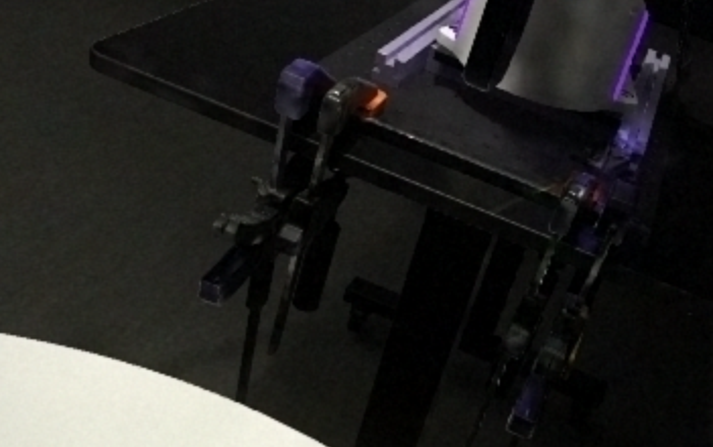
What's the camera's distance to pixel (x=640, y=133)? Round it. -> 2 ft
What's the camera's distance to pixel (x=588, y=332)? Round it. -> 7 ft
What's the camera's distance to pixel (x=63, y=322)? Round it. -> 6 ft
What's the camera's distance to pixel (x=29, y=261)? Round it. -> 6 ft
